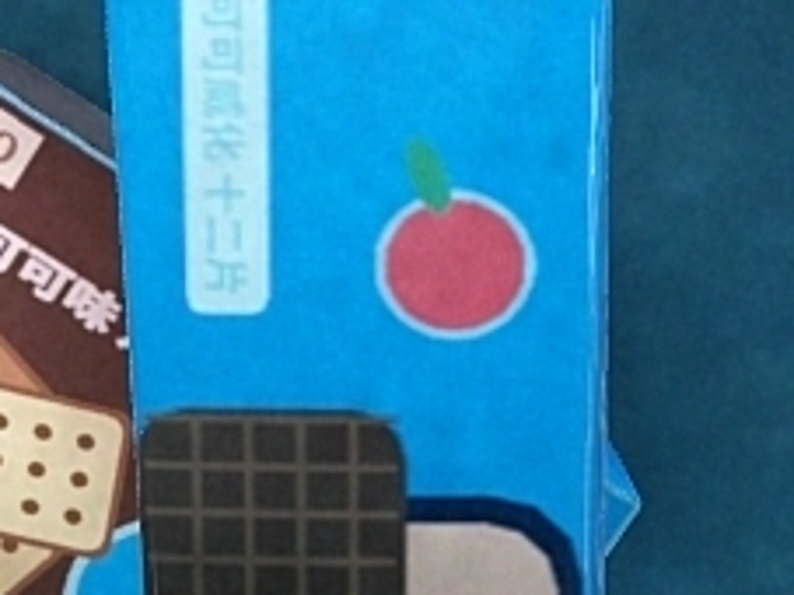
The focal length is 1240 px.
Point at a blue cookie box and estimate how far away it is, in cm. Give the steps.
Position in the image: (372, 397)
Endpoints: (130, 353), (607, 353)
Apparent size = 607 - 130 = 477 px
Physical size ≈ 5.0 cm
Distance = focal length · physical size / apparent size = 1240 · 5.0 / 477 = 13.0 cm
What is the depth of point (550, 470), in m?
0.13
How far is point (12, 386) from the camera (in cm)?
23.9
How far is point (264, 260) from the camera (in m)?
0.13
